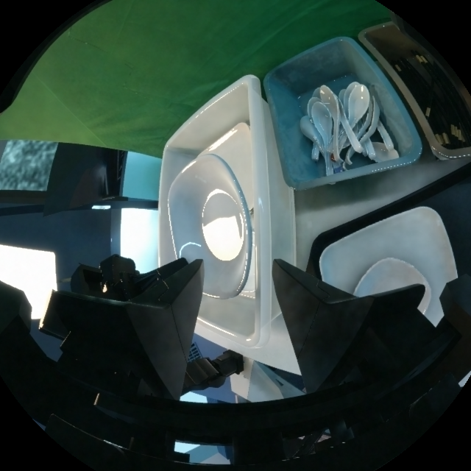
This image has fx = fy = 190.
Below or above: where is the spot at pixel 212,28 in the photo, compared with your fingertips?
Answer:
above
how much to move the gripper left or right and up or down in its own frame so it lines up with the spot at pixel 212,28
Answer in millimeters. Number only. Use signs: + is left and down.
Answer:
[36, -347]
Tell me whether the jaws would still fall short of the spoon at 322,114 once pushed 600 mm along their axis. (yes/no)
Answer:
no
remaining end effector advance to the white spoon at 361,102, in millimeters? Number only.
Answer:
184
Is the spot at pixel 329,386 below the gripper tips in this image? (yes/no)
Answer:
yes
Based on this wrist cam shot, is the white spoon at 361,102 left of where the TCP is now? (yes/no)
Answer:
no
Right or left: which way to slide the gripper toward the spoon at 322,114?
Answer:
right
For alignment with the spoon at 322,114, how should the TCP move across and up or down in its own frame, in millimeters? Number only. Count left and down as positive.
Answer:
[-174, -171]
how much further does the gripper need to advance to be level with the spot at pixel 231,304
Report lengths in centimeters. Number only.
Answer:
24.7
